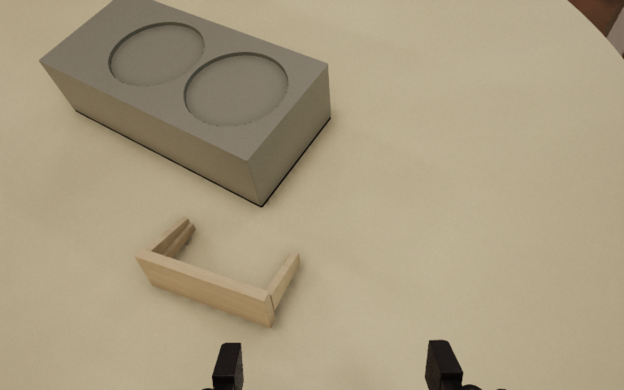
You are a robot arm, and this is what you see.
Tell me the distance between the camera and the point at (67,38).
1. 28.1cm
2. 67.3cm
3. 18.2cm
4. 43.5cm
4
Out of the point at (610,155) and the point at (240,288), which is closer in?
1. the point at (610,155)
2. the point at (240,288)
2
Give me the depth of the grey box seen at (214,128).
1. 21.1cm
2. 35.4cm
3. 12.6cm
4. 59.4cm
2
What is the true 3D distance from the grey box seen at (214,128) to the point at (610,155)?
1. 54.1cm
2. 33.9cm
2
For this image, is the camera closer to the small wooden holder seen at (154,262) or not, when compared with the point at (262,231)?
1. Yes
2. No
1
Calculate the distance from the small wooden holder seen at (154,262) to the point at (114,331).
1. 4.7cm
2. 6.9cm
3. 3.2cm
2
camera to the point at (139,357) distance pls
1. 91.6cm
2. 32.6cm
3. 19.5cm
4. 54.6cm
2
